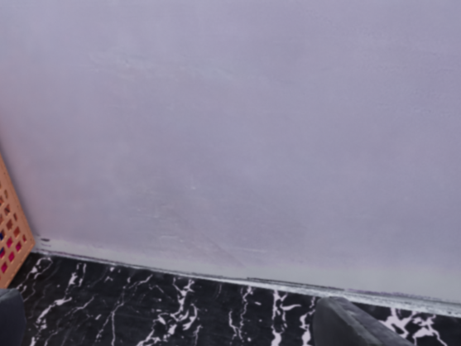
[request] fingertips—the surface at [460, 18] distance, in m?
[reply] Straight-line range from the fingertips to the surface at [460, 18]: 0.444 metres.
[request] Distance of the surface at [451, 36] from the gripper fingertips, in m?
[reply] Distance from the fingertips to the surface at [451, 36]: 0.447 metres.
[request] Current distance from fingertips to the surface at [414, 31], in m?
[reply] The distance from the fingertips to the surface at [414, 31] is 0.439 metres.
